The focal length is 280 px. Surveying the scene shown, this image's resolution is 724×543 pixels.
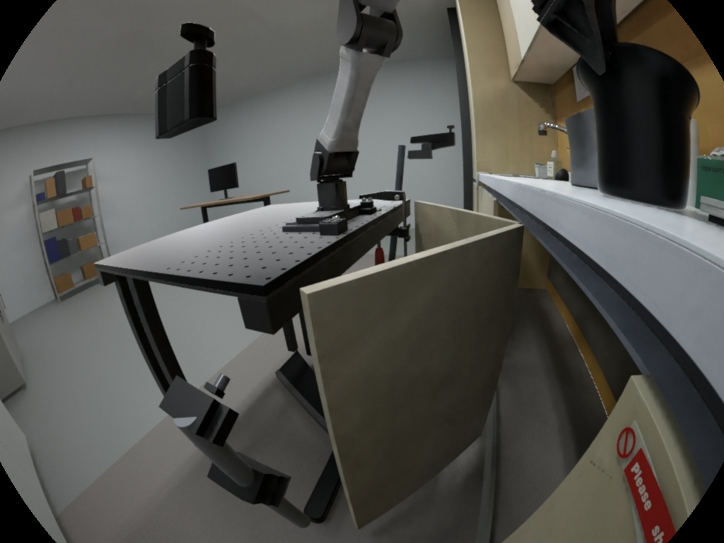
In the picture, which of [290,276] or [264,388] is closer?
[290,276]

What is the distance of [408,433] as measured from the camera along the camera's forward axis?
44.5 centimetres

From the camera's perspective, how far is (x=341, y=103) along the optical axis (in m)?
0.42

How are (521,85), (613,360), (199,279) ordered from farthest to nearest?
(521,85) > (613,360) > (199,279)

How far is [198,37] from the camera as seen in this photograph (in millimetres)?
157

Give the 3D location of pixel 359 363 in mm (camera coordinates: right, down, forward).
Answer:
(-3, 111, 326)

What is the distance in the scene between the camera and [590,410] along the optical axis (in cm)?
78.4

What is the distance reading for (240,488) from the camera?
0.697ft

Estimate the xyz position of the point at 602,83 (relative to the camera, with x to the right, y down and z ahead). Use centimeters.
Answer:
(26.7, -20.9, 17.9)

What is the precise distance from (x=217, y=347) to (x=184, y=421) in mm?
1517

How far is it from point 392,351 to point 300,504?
697 mm

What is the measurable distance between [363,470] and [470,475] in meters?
0.54

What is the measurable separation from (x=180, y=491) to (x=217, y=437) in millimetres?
899

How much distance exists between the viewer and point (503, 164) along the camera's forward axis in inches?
66.59

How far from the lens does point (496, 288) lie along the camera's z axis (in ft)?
1.61

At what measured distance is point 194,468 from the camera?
70.7 centimetres

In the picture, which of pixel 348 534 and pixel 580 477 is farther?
pixel 348 534
